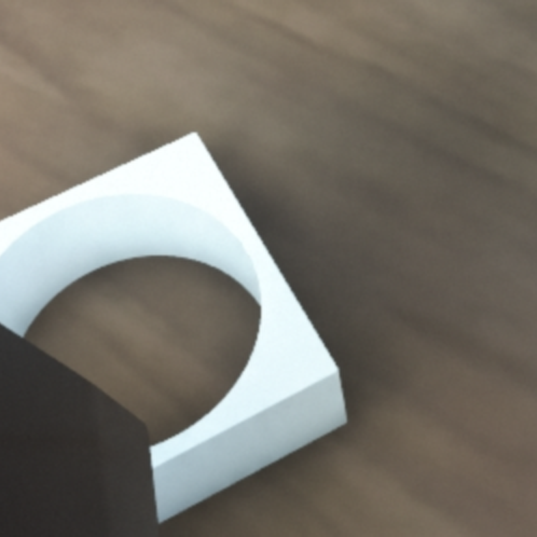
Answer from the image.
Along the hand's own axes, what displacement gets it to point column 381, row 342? left: 0.1 inches / down: 3.0 inches / forward: 6.2 inches
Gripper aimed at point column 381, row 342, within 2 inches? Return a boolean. false
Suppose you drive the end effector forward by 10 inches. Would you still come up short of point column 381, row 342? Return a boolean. false
